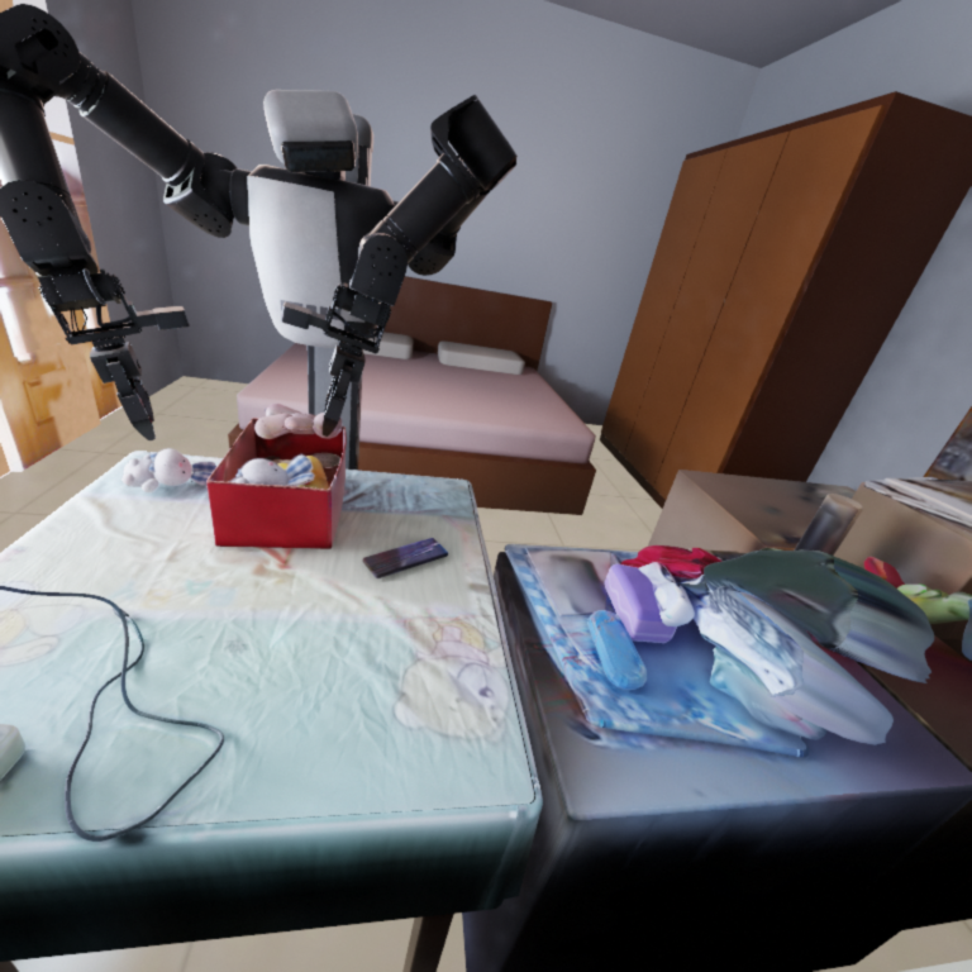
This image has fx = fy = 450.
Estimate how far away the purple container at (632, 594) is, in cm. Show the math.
Physical size ≈ 15.0 cm
Edges: (615, 564), (659, 642)
Size in the image = √((659 - 615)² + (642 - 564)²) = 90 px
Distance = focal length · physical size / size in the image = 450 · 15.0 / 90 = 75.0 cm
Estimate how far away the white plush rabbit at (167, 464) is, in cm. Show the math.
Physical size ≈ 7.3 cm
Edges: (166, 448), (170, 485)
Size in the image = √((170 - 166)² + (485 - 448)²) = 37 px
Distance = focal length · physical size / size in the image = 450 · 7.3 / 37 = 88.8 cm
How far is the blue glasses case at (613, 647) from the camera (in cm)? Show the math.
Physical size ≈ 14.2 cm
Edges: (595, 611), (634, 689)
Size in the image = √((634 - 595)² + (689 - 611)²) = 87 px
Distance = focal length · physical size / size in the image = 450 · 14.2 / 87 = 73.4 cm
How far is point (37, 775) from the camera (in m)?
0.444
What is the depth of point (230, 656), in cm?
59.6
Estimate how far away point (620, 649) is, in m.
0.692
